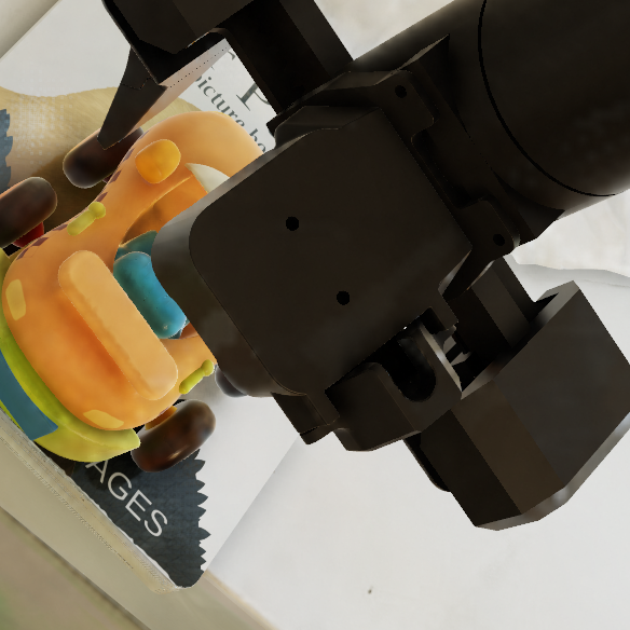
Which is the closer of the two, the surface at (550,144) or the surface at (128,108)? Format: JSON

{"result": "surface at (550,144)"}

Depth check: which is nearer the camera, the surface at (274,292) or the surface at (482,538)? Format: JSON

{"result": "surface at (274,292)"}

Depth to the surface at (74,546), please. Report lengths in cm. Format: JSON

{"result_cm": 64.2}

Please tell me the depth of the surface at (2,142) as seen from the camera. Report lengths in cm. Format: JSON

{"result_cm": 59.3}

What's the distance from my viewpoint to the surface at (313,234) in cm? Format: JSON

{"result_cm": 41.0}

